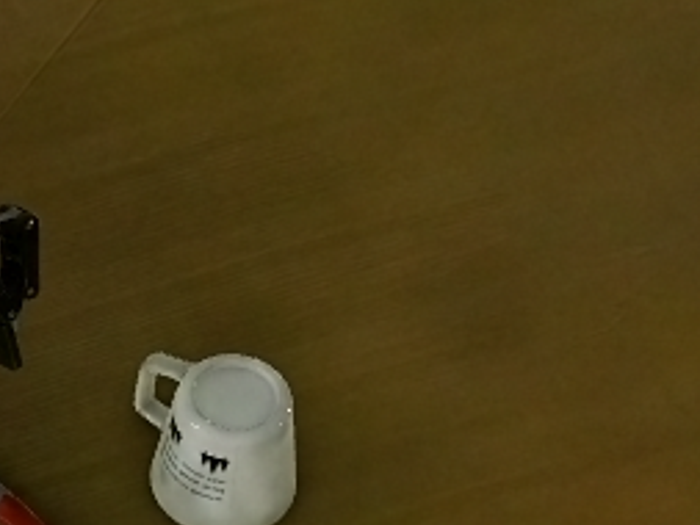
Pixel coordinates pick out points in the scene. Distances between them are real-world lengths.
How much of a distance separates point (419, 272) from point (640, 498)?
23.6 cm

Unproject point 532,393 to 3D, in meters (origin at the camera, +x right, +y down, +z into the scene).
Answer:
(0.124, 0.089, 2.595)

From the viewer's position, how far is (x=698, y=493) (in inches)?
100.58

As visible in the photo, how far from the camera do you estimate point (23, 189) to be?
104.90 inches

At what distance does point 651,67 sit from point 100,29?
404 mm

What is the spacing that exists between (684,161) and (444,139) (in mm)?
175

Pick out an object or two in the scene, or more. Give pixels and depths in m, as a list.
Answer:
- white cup (239,415): 2.442 m

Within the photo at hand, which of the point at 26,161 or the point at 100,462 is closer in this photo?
the point at 100,462

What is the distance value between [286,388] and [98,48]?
0.407 meters

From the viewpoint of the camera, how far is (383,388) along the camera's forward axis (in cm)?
258.4

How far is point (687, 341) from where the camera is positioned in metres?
2.642

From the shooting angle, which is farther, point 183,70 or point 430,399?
point 183,70

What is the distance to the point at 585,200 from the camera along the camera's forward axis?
2.718 metres

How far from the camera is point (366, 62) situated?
9.131 feet

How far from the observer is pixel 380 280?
104.20 inches

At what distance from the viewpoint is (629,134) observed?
2766 mm

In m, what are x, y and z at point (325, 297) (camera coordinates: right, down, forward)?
(-0.017, 0.024, 2.631)
